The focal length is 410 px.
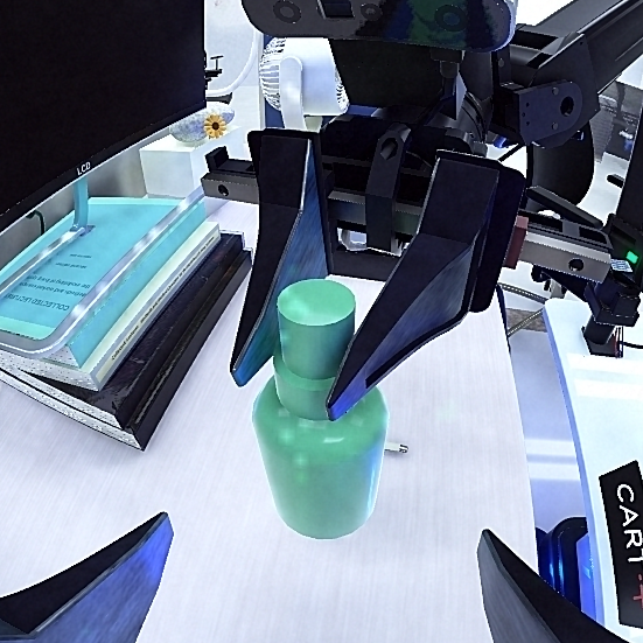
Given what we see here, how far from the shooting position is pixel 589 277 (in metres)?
0.125

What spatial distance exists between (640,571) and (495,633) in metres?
0.346

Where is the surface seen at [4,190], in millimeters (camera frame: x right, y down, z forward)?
(-243, -94, 239)

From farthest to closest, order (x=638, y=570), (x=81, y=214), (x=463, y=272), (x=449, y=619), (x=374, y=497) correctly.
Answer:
(x=81, y=214), (x=638, y=570), (x=449, y=619), (x=374, y=497), (x=463, y=272)

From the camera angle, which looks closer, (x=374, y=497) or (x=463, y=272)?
(x=463, y=272)

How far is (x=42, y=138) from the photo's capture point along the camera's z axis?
26.3 cm

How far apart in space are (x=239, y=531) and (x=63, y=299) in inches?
9.85

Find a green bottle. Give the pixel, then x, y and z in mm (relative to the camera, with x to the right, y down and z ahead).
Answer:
(316, 451), at (-2, 39, 121)

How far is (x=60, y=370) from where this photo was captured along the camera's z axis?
30.7 centimetres

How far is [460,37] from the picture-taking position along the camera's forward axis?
84 millimetres

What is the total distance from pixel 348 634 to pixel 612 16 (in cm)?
43.9

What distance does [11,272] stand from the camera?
1.200ft

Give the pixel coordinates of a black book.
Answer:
[155, 403]

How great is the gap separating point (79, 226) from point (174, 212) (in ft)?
0.387

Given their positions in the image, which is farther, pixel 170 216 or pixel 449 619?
pixel 170 216

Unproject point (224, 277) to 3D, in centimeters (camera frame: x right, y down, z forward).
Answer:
(-11.3, -5.1, 47.1)

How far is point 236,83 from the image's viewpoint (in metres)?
0.755

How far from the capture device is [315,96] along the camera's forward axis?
726 millimetres

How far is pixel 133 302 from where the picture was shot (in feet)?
1.194
